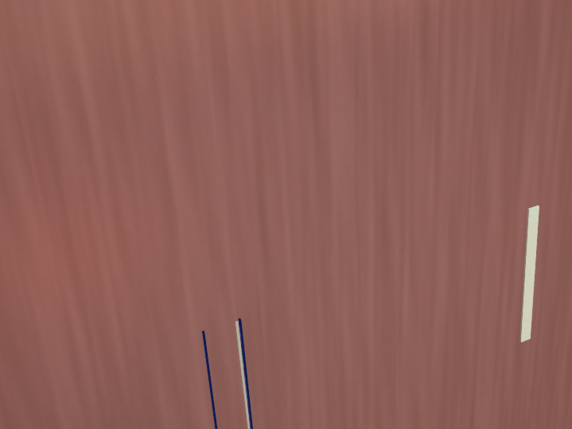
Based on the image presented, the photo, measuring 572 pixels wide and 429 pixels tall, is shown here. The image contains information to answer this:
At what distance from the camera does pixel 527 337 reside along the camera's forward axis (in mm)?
1408

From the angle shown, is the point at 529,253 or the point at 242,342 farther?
the point at 529,253

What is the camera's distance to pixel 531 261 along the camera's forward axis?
1338mm

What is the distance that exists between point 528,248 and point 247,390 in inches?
17.44

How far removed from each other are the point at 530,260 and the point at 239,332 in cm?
44.6

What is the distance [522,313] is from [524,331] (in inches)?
1.36

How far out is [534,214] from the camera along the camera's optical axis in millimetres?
1299

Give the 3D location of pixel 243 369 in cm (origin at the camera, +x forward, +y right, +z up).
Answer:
(118.5, -5.3, -19.3)

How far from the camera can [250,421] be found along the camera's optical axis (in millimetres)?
1225

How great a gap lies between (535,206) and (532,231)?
0.037 m

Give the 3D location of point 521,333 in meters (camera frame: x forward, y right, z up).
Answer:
(1.397, 0.347, -0.175)

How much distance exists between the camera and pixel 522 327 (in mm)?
1393

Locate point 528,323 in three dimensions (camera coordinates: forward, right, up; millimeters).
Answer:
(1395, 357, -161)

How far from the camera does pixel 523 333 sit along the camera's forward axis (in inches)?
55.15

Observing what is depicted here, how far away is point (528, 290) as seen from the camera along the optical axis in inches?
53.65

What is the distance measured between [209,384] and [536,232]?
0.500m

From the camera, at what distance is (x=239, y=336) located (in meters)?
1.159

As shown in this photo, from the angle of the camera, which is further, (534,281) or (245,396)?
(534,281)

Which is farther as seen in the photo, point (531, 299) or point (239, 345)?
point (531, 299)

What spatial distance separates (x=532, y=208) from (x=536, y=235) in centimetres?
4.7

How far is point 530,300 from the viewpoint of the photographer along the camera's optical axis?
1.374 metres
